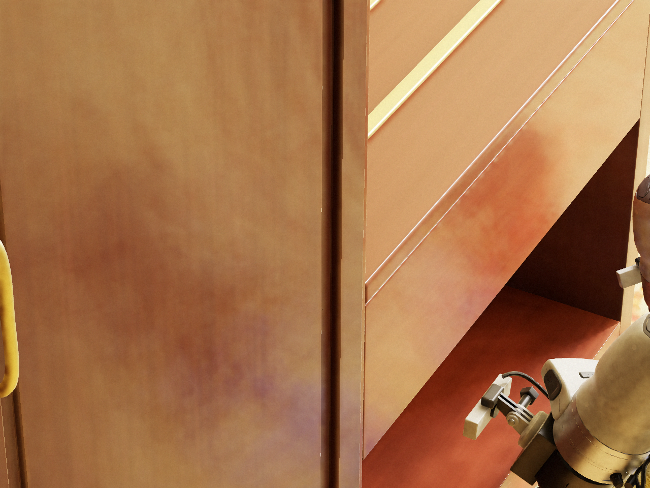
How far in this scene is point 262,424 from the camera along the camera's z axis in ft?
7.061

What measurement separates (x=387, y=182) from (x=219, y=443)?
0.468 meters

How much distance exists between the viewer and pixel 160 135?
5.968 feet

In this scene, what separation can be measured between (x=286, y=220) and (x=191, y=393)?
0.177 meters

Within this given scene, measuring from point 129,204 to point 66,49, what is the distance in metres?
0.183

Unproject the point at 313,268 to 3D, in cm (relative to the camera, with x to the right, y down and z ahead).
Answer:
(-1.1, 2.1, 215.2)

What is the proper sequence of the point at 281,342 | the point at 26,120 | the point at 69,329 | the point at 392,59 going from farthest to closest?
the point at 392,59, the point at 281,342, the point at 69,329, the point at 26,120

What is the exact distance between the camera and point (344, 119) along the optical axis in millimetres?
2107

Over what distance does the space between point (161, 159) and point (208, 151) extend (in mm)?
75

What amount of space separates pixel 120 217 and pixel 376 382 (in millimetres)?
667

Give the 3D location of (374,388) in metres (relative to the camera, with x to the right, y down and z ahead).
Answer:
(0.049, 0.143, 2.415)

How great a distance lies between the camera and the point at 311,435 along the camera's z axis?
89.14 inches

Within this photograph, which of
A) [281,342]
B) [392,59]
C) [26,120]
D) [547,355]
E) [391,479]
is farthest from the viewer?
[547,355]

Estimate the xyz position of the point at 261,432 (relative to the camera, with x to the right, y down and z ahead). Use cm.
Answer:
(-5.6, 16.7, 215.6)

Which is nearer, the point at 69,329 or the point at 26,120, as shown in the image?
the point at 26,120

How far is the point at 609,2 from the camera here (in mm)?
2747

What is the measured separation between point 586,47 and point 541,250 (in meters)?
0.503

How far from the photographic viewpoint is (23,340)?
67.80 inches

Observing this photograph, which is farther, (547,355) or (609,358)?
(547,355)

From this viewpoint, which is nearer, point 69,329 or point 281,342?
point 69,329

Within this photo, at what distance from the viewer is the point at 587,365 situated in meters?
2.287

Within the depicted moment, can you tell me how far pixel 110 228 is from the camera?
5.874ft

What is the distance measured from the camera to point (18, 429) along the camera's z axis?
1.759m
